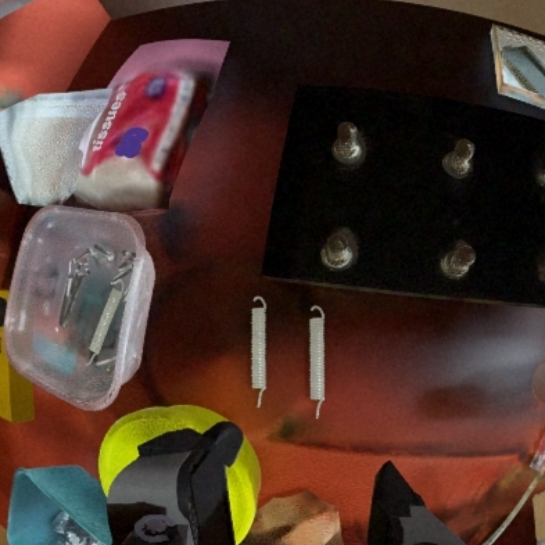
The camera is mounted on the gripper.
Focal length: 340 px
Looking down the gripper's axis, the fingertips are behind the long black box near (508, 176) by 7.6 centimeters.
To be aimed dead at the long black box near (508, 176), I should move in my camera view up.
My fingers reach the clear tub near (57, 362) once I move 18.0 centimeters left, 0.2 centimeters up and 8.9 centimeters forward.
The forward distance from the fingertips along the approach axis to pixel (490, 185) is 7.7 centimeters.
